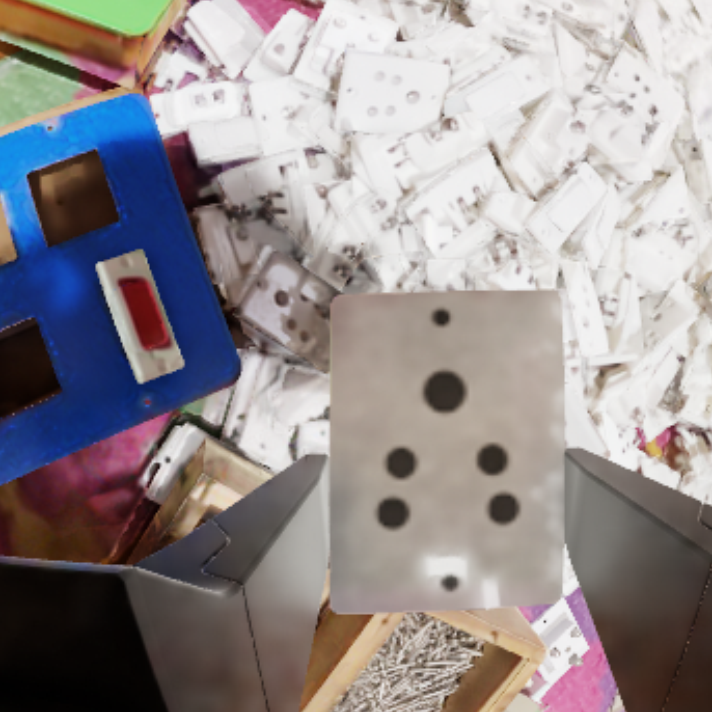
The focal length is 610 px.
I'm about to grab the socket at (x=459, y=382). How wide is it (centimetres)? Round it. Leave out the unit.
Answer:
4
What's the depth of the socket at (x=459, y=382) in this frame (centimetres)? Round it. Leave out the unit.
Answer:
11
